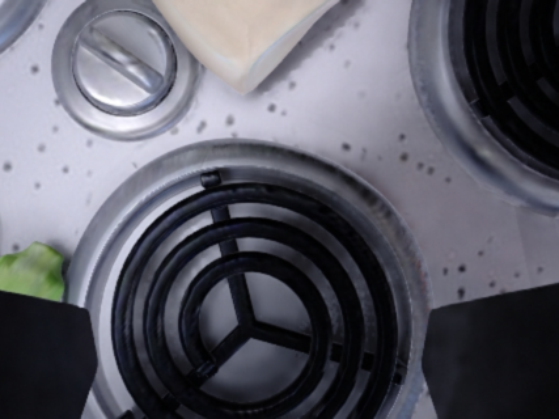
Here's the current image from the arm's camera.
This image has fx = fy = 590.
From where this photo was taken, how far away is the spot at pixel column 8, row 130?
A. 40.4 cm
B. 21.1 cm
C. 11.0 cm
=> B
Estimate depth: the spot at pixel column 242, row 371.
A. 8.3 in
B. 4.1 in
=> A
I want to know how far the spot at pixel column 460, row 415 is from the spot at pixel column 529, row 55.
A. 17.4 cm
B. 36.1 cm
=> A
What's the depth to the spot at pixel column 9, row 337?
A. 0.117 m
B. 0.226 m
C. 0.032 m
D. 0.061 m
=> D
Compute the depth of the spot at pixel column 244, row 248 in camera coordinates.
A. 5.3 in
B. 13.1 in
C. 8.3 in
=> C
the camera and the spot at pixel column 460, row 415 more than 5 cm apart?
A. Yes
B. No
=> A
